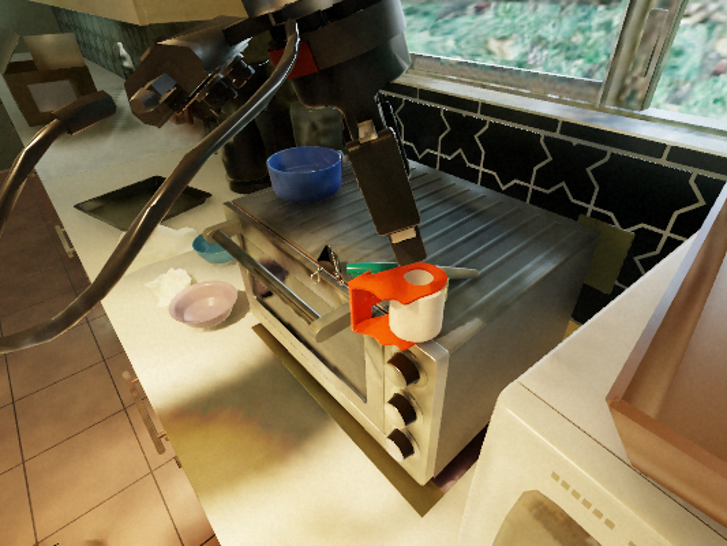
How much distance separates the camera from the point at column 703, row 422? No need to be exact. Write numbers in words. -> Twenty-two centimetres
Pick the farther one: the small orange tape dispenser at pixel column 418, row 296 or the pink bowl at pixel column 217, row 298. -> The pink bowl
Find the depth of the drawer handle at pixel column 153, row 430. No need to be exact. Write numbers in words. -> Seventy-four centimetres
